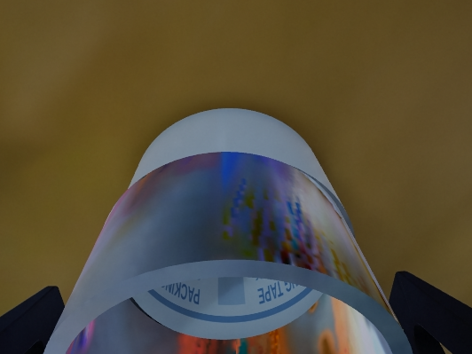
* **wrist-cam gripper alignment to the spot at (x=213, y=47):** 0.4 centimeters left; 6.1 centimeters up
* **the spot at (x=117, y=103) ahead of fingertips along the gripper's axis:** 6.2 centimeters
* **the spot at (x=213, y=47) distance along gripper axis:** 6.2 centimeters
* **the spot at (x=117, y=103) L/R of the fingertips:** Left
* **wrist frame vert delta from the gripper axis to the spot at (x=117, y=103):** 4.0 centimeters up
